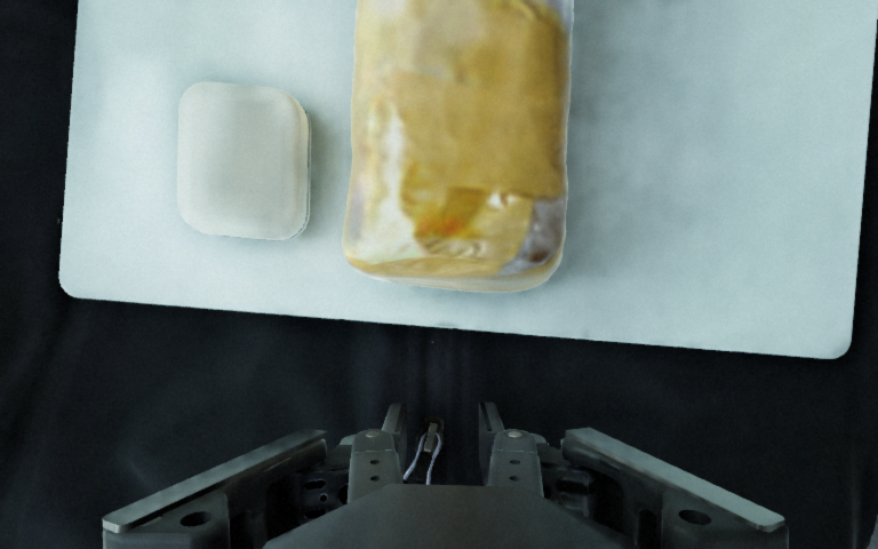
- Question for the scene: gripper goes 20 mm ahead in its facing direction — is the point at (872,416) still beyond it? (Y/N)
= N
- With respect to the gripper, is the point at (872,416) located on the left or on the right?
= right
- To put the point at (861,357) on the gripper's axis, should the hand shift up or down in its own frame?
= up
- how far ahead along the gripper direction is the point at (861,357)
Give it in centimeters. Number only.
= 0.9
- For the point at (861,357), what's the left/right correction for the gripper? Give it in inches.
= 6.5 to the right
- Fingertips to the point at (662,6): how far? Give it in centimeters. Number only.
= 18.0
